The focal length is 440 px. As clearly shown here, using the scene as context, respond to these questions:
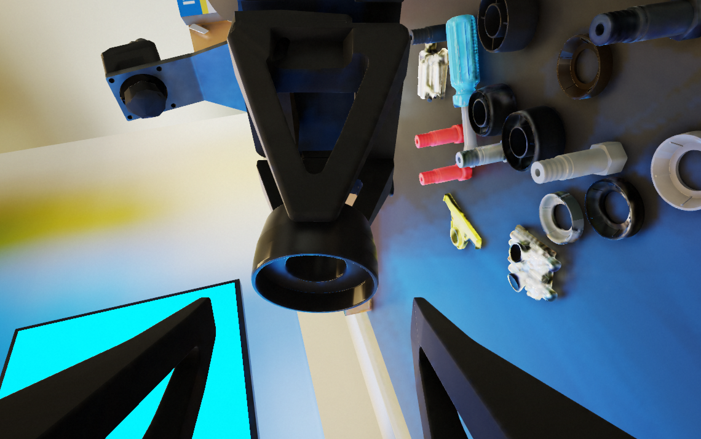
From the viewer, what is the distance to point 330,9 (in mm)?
180

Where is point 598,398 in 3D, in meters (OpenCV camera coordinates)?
(0.188, 0.136, 0.336)

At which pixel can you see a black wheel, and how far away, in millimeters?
(280, 264), 151 millimeters

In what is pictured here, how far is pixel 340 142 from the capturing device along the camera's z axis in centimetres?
14.5

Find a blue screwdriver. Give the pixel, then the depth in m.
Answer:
[465,32], 0.384 m

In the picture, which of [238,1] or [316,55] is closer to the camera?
[316,55]

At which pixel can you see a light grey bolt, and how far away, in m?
[472, 157], 0.356 m

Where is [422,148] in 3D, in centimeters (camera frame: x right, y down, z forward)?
(9.5, -9.4, 58.5)

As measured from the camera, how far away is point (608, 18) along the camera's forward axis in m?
0.192

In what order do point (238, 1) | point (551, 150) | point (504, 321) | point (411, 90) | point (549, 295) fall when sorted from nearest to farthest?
point (238, 1) → point (551, 150) → point (549, 295) → point (504, 321) → point (411, 90)

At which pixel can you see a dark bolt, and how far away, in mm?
(691, 18), 198 mm

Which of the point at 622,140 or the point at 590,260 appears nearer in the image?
the point at 622,140

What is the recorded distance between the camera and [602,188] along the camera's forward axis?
0.282 meters

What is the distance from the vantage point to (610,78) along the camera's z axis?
26.3cm

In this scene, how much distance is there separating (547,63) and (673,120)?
106 mm

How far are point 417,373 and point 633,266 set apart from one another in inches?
8.72

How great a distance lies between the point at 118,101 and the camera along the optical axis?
0.670 ft

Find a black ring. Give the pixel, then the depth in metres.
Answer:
[599, 222], 0.289 metres

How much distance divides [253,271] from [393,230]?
677 mm

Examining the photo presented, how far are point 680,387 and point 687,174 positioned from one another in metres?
0.127

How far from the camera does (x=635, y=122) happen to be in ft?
0.828

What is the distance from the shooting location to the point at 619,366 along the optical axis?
306mm
